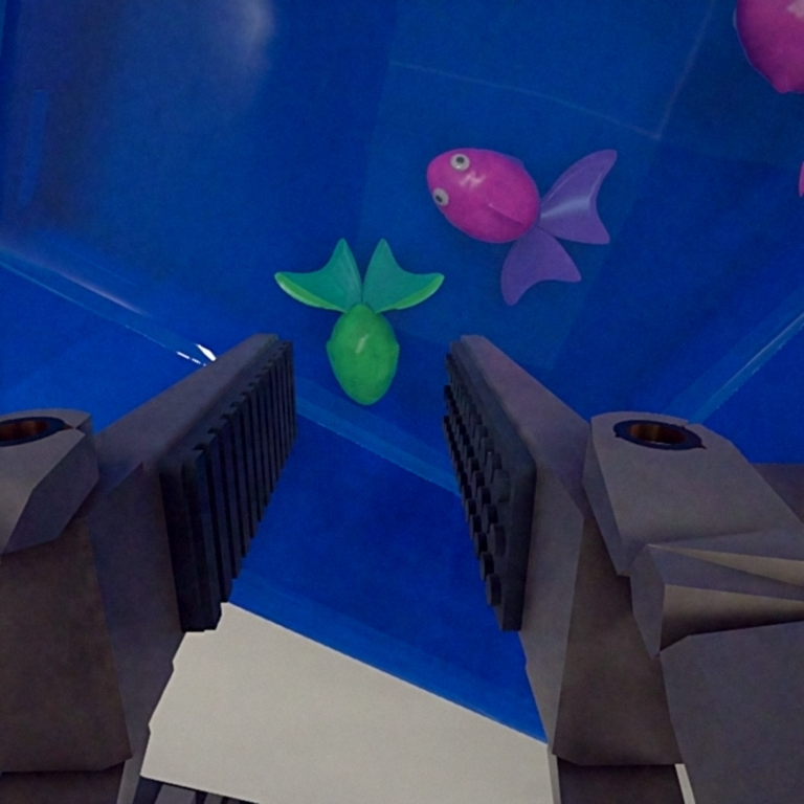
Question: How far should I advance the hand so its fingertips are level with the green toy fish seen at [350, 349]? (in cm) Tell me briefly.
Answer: 2.5 cm more.

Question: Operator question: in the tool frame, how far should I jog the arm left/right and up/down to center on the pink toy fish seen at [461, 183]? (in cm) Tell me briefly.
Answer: Shift 1.8 cm to the right and 3.7 cm up.

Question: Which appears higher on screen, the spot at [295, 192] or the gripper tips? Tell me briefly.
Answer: The spot at [295, 192] is higher in the camera image.

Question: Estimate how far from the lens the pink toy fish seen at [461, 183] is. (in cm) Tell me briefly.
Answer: The depth is 10.3 cm.

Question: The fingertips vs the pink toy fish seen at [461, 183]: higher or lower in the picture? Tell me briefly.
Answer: The fingertips are lower in the picture.

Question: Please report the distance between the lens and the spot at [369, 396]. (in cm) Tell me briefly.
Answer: Around 13.2 cm.

